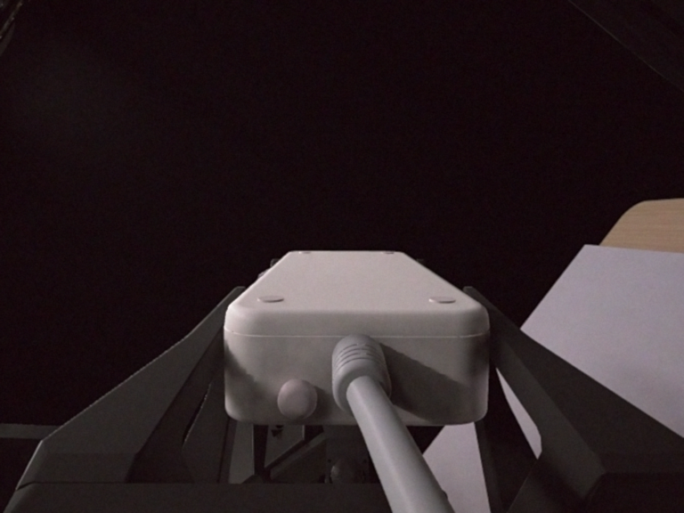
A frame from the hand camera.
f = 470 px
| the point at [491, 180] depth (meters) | 1.5 |
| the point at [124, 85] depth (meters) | 1.4 |
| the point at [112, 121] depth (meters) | 1.4 |
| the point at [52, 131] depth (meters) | 1.4 |
